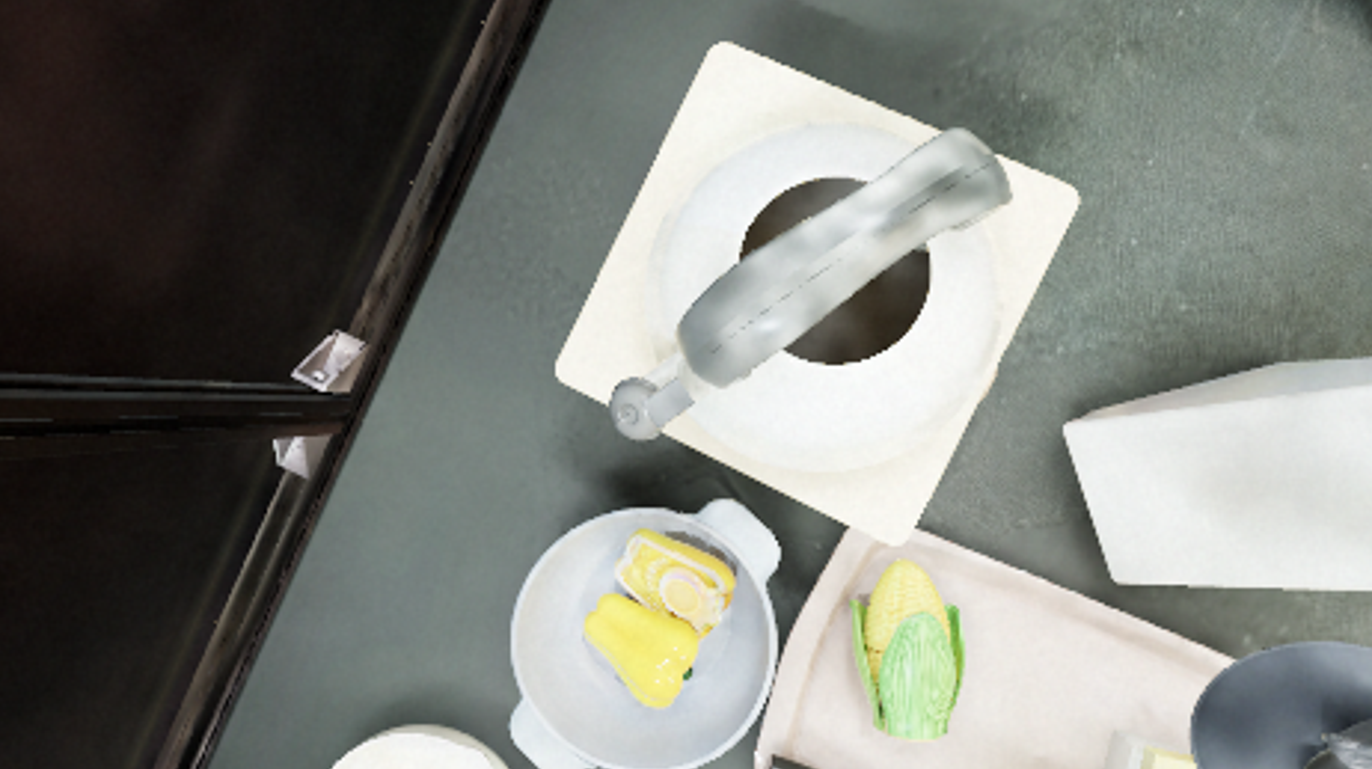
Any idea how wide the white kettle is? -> approx. 0.116 metres
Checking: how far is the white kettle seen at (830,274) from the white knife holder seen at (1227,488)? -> approx. 0.235 metres
